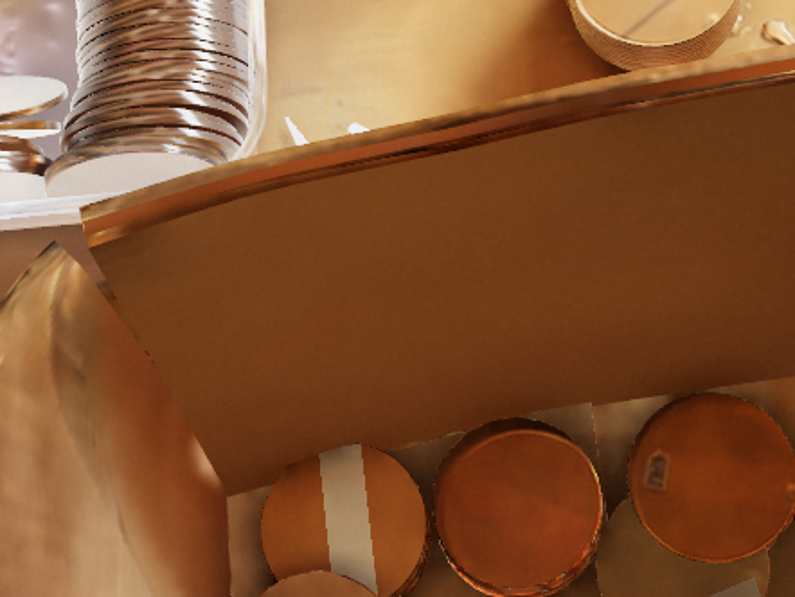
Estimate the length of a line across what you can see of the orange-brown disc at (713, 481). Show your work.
True size ≈ 5.0 cm
Edges: (713, 392), (713, 562)
Size in the image = 562 − 392 = 170 px
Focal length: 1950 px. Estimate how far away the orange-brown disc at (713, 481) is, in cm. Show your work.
Distance from the camera = focal length × true size ÷ size in the image = 1950 × 5.0 ÷ 170 = 57.4 cm
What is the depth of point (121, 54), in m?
0.53
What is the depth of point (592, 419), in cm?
58.8
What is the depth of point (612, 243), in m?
0.50
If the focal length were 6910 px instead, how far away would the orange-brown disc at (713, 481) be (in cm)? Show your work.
Distance from the camera = focal length × true size ÷ size in the image = 6910 × 5.0 ÷ 170 = 203.2 cm
